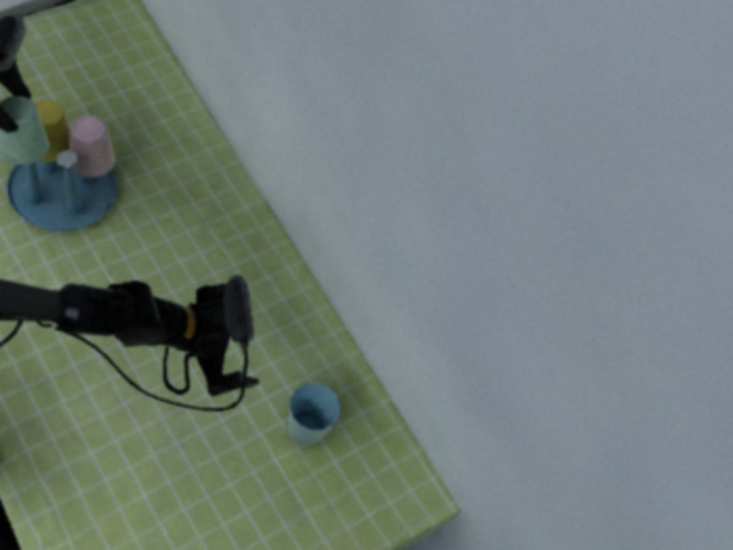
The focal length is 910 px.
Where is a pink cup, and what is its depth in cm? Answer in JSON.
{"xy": [88, 146], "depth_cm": 147.0}
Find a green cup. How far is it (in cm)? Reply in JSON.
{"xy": [27, 134], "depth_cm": 135.7}
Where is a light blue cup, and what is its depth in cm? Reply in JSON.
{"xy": [316, 418], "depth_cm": 141.9}
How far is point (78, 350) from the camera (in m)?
1.426
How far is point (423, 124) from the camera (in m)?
1.087
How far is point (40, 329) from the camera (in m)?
1.436
